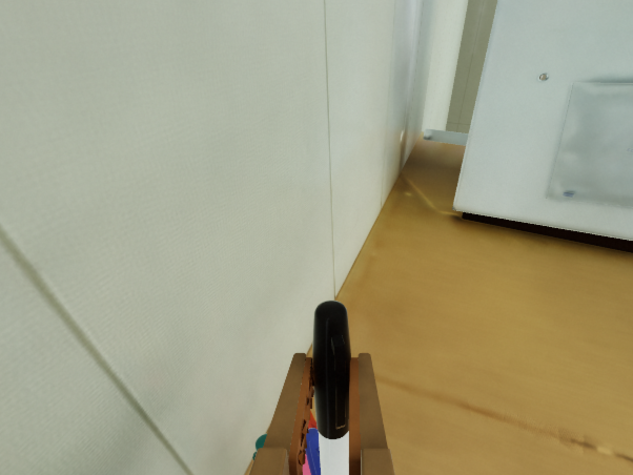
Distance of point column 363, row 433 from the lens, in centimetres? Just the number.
8.4
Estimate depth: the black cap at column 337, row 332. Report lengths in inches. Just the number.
3.9
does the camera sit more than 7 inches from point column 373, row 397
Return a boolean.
false
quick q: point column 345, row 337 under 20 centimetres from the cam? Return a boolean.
true
